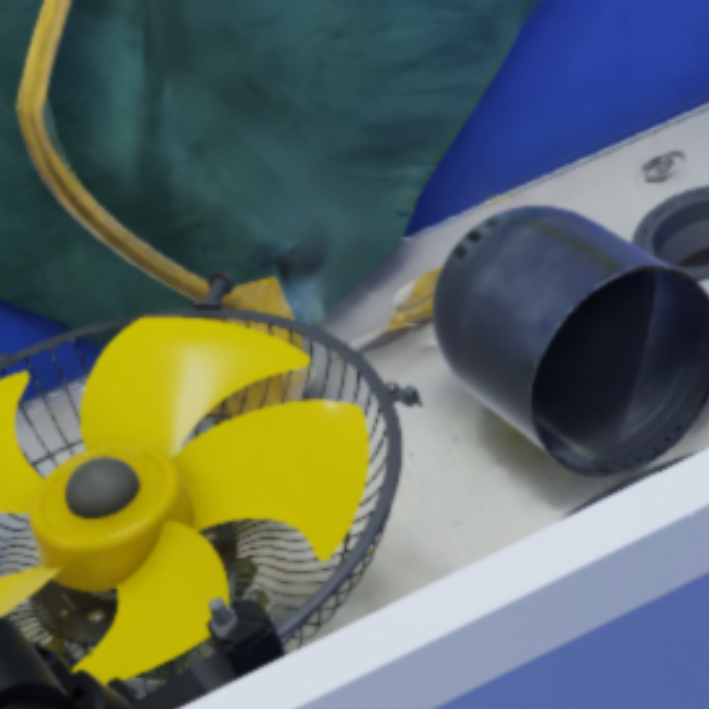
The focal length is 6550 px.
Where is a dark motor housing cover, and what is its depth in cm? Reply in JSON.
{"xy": [566, 321], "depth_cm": 334.3}
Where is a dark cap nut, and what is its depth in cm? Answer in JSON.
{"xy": [97, 480], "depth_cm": 313.4}
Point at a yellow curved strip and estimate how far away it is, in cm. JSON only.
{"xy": [123, 246], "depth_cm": 329.3}
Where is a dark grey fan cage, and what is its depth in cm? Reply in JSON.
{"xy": [235, 577], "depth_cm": 320.2}
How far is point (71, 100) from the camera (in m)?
3.32
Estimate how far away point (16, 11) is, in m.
3.28
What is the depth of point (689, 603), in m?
2.49
